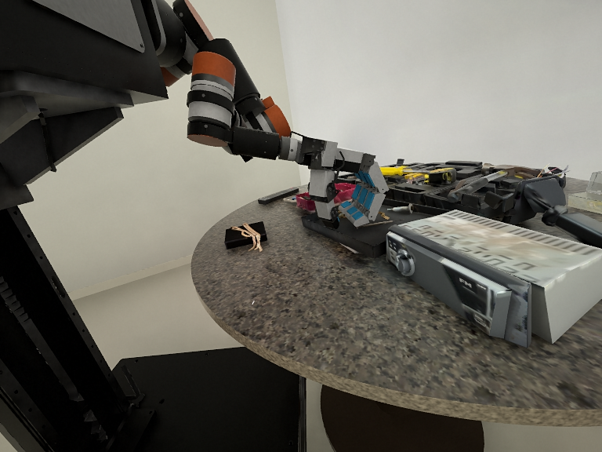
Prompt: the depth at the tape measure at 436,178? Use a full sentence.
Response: In this image, the depth of the tape measure at 436,178 is roughly 62.5 cm.

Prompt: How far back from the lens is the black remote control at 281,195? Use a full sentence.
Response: The camera is separated from the black remote control at 281,195 by 86.2 cm.

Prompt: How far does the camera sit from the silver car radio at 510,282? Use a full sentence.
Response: In camera coordinates, the silver car radio at 510,282 has a depth of 21.8 cm.

